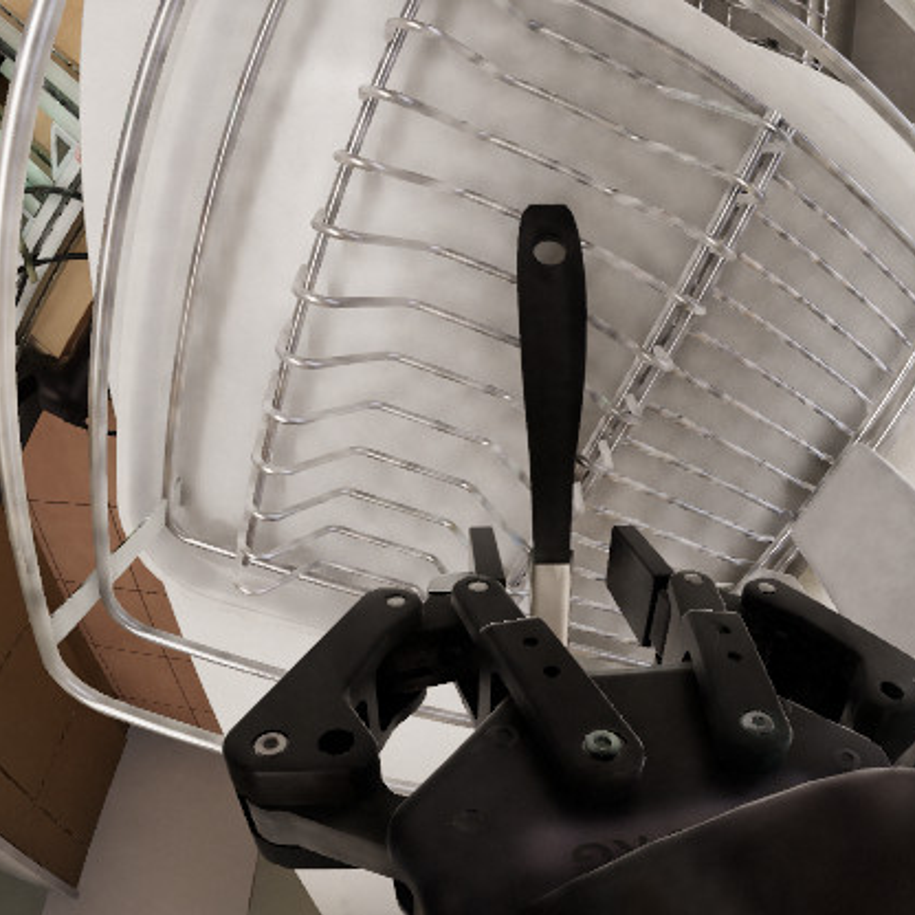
### Relative to the gripper, how far over to the left or right is the black-handled utensil at (561,366) in centimetres?
right: 0.7

### Relative to the gripper, how far over to the left or right is the surface at (476,399) in centimetres?
left: 1.7

### Relative to the gripper, how far over to the left or right is the surface at (223,273) in centimetres?
left: 12.9

